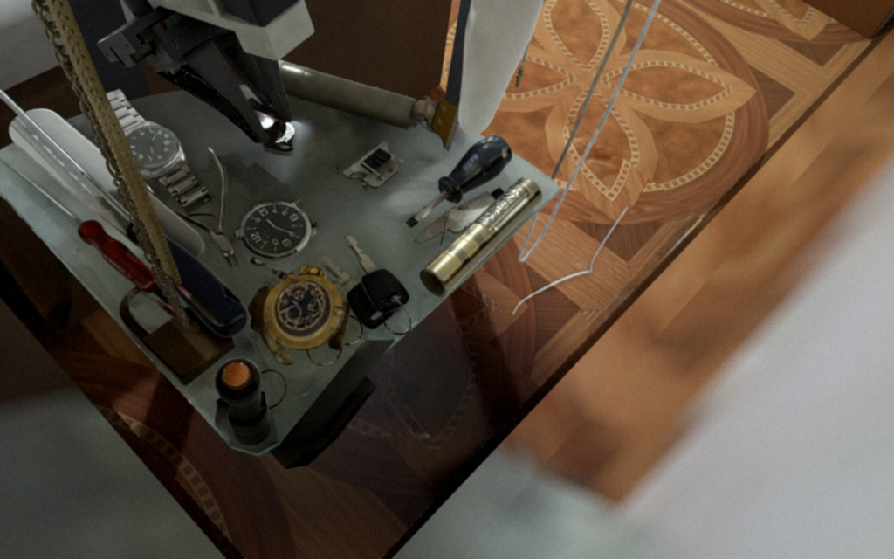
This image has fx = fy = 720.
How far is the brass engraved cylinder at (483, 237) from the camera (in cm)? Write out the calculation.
Physical size ≈ 2.4 cm
Opposite edges: (468, 222), (494, 248)
Size in pixels = √((494 - 468)² + (248 - 222)²) = 37 px
Distance = focal length × physical size / size in pixels = 720 × 2.4 / 37 = 46.7 cm
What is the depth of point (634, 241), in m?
1.427
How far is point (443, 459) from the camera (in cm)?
113.9
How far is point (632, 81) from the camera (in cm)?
168.8
